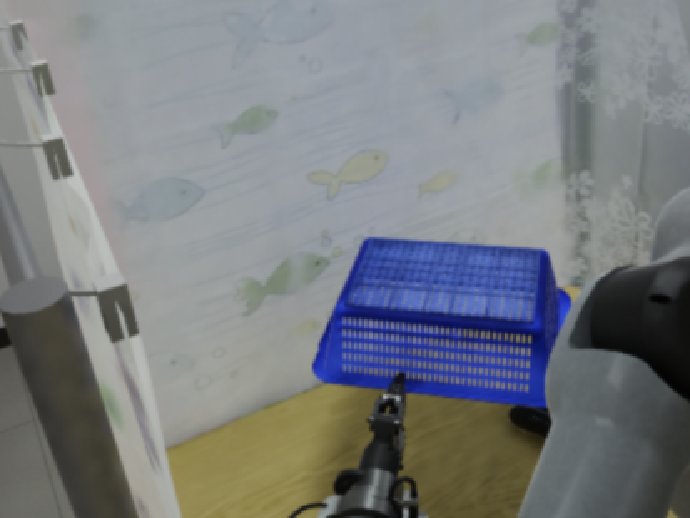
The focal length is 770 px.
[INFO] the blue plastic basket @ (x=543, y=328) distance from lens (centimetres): 100.0
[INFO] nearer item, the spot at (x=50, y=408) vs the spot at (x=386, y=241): spot at (x=50, y=408)
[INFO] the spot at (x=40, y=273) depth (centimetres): 31.1
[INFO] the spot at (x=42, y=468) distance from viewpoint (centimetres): 233.2
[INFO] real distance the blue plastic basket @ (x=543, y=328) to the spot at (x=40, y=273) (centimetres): 79.0
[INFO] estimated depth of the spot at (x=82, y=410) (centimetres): 28.8
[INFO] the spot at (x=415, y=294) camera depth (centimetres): 107.1
